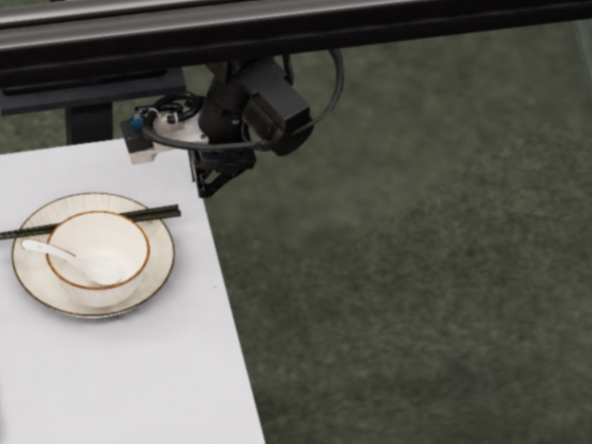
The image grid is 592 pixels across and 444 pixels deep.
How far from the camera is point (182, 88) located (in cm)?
455.9

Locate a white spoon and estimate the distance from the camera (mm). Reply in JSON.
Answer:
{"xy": [111, 274], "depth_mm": 4346}

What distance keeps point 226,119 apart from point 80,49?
164.6 cm

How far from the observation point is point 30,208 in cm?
443.5

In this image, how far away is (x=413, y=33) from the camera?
2670mm

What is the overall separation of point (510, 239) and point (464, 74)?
31.5 centimetres

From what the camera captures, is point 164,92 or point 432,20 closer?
point 432,20

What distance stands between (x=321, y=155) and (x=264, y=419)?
476mm

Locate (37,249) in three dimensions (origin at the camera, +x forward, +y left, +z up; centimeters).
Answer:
(428.5, 29.1, -3.1)

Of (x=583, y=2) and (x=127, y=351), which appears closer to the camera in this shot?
(x=583, y=2)

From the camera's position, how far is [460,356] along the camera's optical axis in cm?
511.6

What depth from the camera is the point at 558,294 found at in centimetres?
519.1

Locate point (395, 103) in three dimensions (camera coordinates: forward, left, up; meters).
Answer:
(5.414, -0.141, 0.168)

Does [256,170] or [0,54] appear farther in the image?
[256,170]

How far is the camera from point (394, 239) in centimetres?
524.8

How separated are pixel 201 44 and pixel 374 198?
8.720 ft

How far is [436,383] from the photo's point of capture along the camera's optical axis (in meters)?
5.085

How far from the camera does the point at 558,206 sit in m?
5.295
